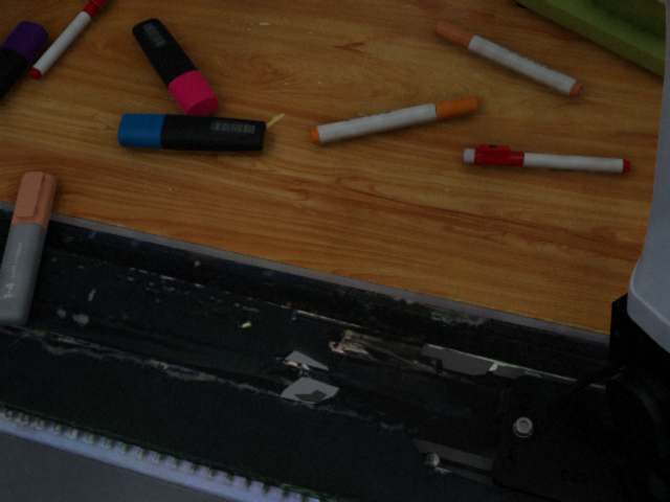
In this image, the depth of the white pen at pixel (57, 51) is roughly 732 millimeters.
A string stretched from point (76, 69) to the white pen at pixel (57, 51) would measure 21 millimeters.
From where the picture was taken, point (254, 294) is about 625 millimeters away.
